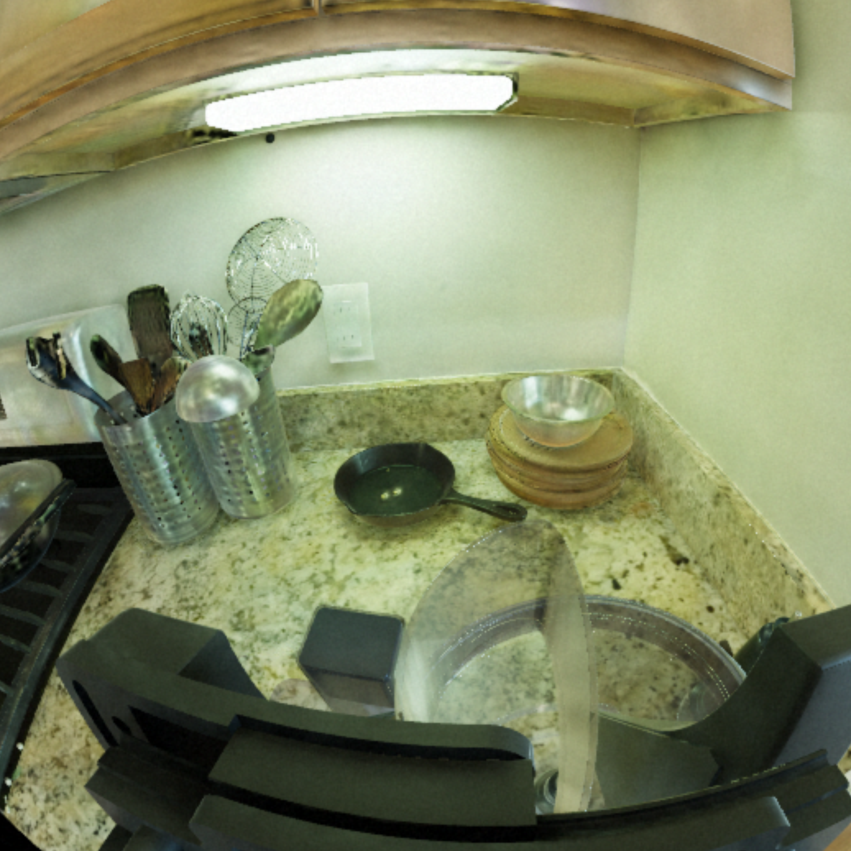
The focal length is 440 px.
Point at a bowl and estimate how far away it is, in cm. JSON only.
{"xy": [570, 408], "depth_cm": 59.2}
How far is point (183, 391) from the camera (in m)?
0.339
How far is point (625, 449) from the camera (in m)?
0.522
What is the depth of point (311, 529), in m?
0.509
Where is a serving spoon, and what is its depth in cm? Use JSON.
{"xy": [298, 298], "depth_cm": 44.1}
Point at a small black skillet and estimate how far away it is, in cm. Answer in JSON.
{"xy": [401, 475], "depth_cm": 60.4}
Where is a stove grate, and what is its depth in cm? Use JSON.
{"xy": [40, 653], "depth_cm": 25.6}
